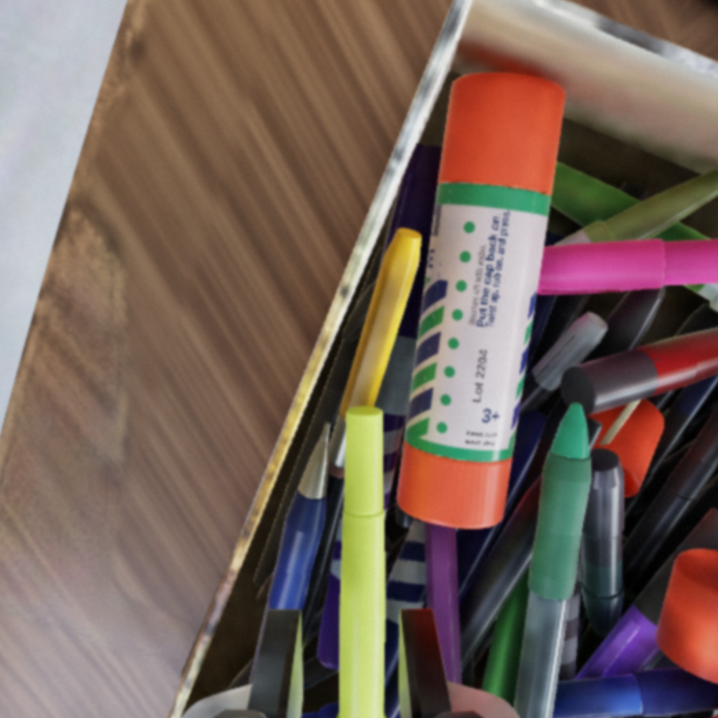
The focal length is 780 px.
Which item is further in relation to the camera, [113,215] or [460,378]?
[113,215]

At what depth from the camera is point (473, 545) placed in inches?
8.09

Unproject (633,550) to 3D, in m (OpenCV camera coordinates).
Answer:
(0.080, 0.056, 0.228)

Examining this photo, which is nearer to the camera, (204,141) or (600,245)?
(600,245)

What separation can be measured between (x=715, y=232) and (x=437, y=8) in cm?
10.3

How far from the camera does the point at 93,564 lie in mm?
276

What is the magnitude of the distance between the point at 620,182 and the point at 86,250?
0.165 metres

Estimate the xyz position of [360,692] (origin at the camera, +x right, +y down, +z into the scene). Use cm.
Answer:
(0.0, 7.9, 18.6)

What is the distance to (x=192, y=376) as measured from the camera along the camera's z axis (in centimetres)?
25.6

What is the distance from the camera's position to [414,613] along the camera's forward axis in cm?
16.4

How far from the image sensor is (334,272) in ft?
0.800

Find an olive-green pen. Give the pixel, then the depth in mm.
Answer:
(656, 215), 199 mm

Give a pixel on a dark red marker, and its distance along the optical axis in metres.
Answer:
(655, 363), 0.191 metres

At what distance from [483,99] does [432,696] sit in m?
0.120

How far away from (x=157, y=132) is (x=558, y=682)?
0.633 ft

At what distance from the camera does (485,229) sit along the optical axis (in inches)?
6.75

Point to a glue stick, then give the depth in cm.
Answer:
[467,323], 17.5 cm

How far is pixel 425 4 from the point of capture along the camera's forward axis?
0.731 ft

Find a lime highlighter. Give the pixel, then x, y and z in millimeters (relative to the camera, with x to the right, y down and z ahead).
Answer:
(368, 518), at (2, 36, 178)

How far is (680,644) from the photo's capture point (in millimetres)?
183

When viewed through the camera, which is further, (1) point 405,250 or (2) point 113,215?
(2) point 113,215
